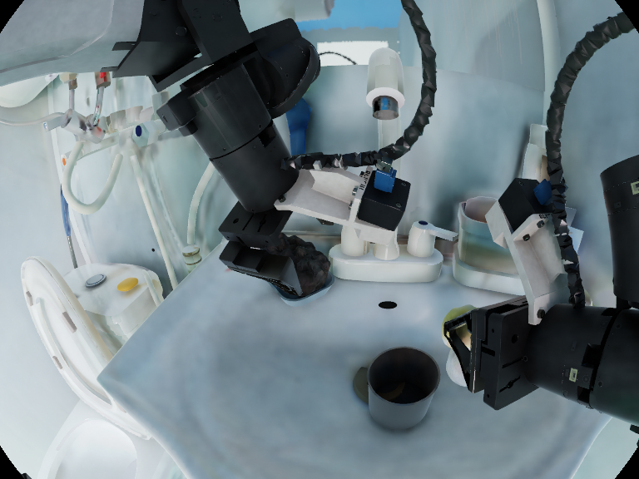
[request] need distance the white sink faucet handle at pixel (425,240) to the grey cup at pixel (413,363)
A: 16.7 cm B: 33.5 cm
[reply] A
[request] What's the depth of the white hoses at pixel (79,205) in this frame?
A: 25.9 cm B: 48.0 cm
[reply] A
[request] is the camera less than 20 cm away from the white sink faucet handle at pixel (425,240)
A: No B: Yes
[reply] A
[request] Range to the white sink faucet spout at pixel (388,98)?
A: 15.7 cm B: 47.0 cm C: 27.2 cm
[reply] A
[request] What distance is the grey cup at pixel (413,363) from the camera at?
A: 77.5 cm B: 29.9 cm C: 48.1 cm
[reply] B
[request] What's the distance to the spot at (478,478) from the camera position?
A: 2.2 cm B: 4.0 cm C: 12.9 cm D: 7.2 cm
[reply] C
